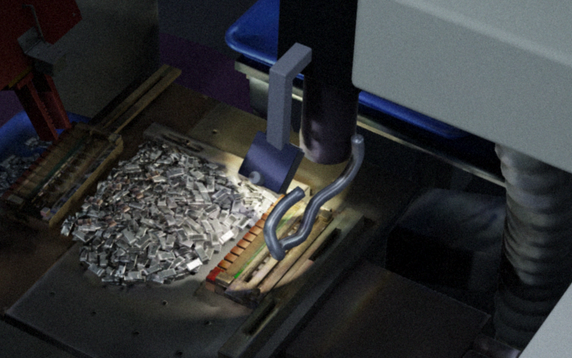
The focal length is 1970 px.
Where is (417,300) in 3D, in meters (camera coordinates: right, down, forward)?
(0.131, 0.121, 1.963)

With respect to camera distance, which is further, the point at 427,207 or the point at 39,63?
the point at 427,207

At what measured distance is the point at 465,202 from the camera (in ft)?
9.501

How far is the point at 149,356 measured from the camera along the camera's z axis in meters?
1.871

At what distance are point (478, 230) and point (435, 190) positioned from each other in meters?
0.103

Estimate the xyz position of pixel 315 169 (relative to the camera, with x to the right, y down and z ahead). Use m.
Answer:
(0.031, -0.010, 2.083)

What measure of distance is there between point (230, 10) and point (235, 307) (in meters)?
1.728

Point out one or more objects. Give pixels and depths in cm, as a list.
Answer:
- slotted metal bar (323,248): 198.4 cm
- slotted tray (77,145): 207.4 cm

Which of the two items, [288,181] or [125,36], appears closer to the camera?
[288,181]

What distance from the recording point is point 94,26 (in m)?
2.564

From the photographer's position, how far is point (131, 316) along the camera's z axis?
1.909 meters

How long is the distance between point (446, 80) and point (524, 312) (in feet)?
1.892

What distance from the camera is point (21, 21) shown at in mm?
1950

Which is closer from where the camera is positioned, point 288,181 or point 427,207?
point 288,181

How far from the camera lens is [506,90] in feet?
5.546

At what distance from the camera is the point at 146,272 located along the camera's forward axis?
1941 mm

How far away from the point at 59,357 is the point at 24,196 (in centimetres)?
72.5

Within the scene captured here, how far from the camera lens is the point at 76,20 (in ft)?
6.600
